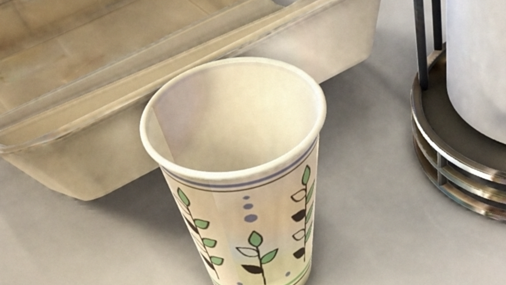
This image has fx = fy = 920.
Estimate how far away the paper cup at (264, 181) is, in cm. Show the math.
True size ≈ 12.5 cm
Endpoints: (205, 63), (310, 271)
Size in the image = √((310 − 205)² + (271 − 63)²) = 233 px
Depth = focal length × true size ÷ size in the image = 920 × 12.5 ÷ 233 = 49.4 cm
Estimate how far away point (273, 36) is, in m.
0.505
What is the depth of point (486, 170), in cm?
51.1
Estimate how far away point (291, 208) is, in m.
0.447
